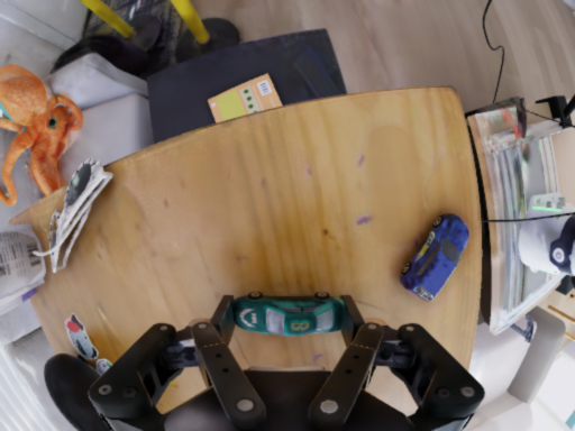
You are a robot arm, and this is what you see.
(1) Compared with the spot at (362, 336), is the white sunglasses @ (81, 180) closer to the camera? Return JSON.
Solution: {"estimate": false}
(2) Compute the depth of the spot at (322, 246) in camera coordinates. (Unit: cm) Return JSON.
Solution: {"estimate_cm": 16.9}
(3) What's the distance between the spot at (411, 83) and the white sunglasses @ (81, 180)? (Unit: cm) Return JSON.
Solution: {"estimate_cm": 132.9}
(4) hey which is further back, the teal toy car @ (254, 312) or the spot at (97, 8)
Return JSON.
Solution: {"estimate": "spot at (97, 8)"}
